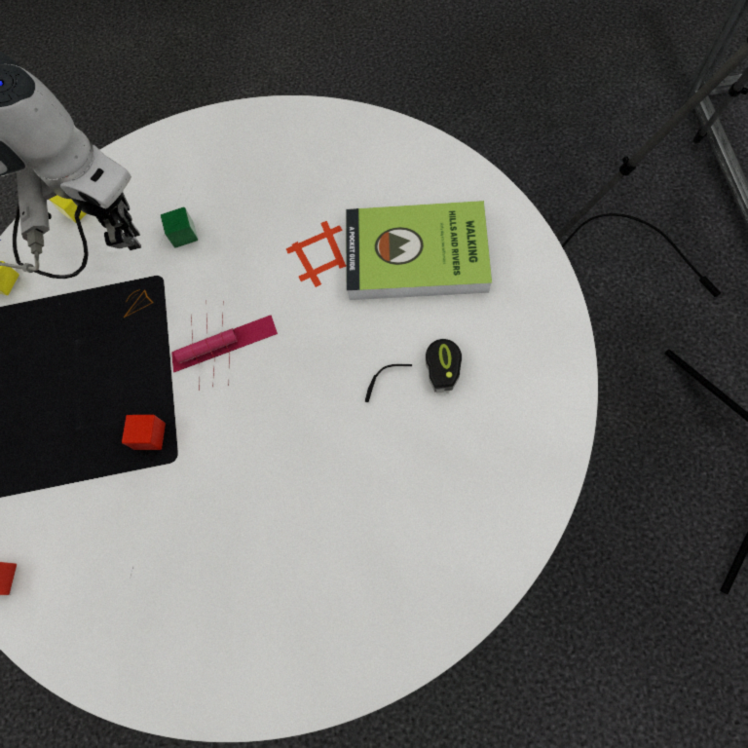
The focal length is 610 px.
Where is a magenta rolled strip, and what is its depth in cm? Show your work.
Pixel: (208, 349)
Endpoints: (173, 368), (276, 331)
Size in pixels = √((276 - 173)² + (368 - 331)²) = 109 px
Physical size ≈ 19.6 cm
Depth = focal length × physical size / size in pixels = 610 × 19.6 / 109 = 109.7 cm
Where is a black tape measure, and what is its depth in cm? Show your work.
Pixel: (441, 360)
Endpoints: (443, 338), (443, 392)
Size in pixels = 392 - 338 = 54 px
Physical size ≈ 9.3 cm
Depth = focal length × physical size / size in pixels = 610 × 9.3 / 54 = 105.1 cm
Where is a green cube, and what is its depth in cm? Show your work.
Pixel: (184, 228)
Endpoints: (173, 210), (184, 245)
Size in pixels = √((184 - 173)² + (245 - 210)²) = 37 px
Physical size ≈ 6.7 cm
Depth = focal length × physical size / size in pixels = 610 × 6.7 / 37 = 110.5 cm
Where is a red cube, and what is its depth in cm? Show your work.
Pixel: (142, 427)
Endpoints: (123, 432), (163, 432)
Size in pixels = 163 - 123 = 40 px
Physical size ≈ 6.3 cm
Depth = focal length × physical size / size in pixels = 610 × 6.3 / 40 = 96.1 cm
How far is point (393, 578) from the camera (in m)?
0.940
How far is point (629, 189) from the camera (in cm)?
205.5
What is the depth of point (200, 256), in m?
1.174
